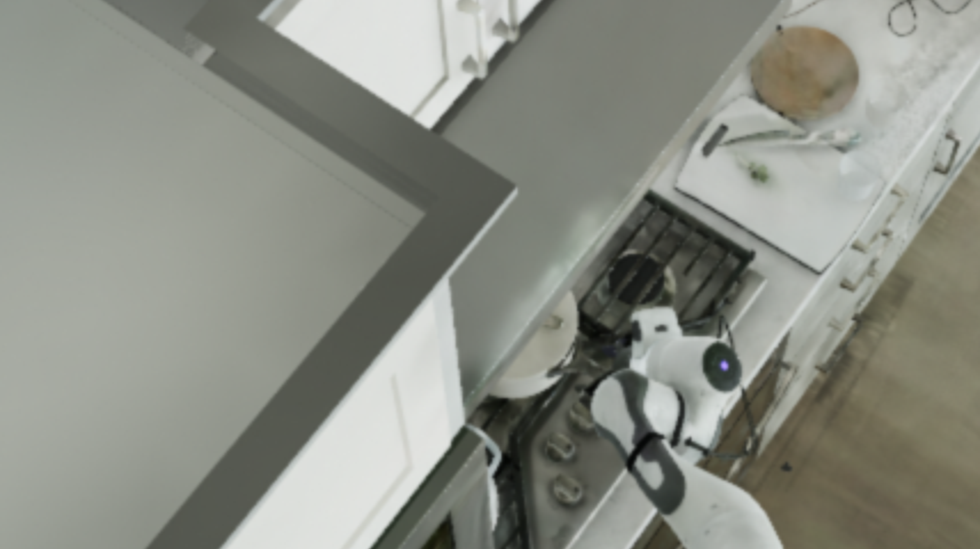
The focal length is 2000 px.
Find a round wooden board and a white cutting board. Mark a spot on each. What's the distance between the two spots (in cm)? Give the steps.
Round wooden board: pixel (820, 78), depth ≈ 343.1 cm
White cutting board: pixel (823, 223), depth ≈ 330.2 cm
Gap in the image plane ≈ 24.4 cm
Depth gap = 343.1 - 330.2 = 12.9 cm
Distance = √(gap in the image plane² + depth gap²) = √(24.4² + 12.9²) = 27.6 cm
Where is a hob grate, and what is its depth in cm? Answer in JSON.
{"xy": [729, 284], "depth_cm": 321.3}
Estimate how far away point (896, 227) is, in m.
3.862
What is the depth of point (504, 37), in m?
2.325
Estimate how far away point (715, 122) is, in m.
3.396
